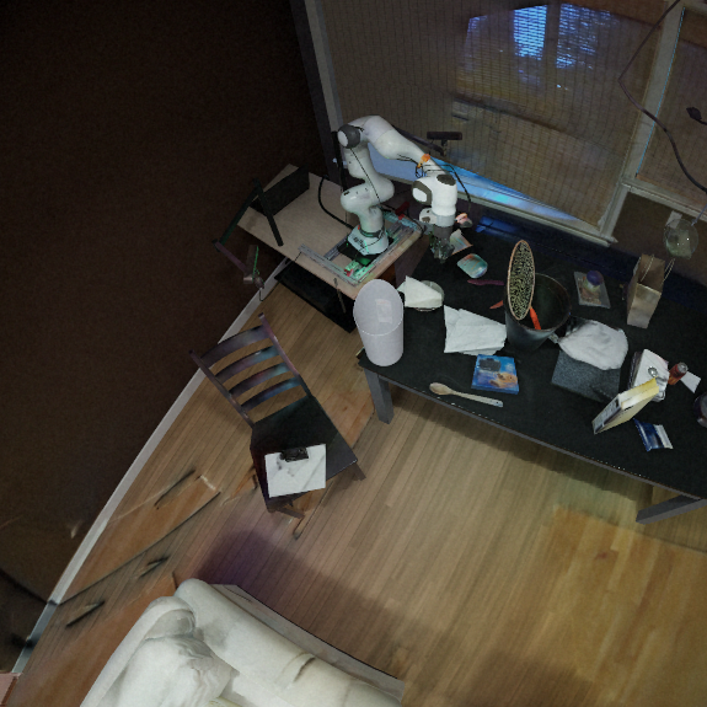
Prompt: Please, the length of the tall frosted plastic bin @ x=371, y=320? [feet]
Response: 1.2

Prompt: Which would the camera see as farther away: the brown paper bag @ x=643, y=294 or the dark chair @ x=288, y=427?
Response: dark chair

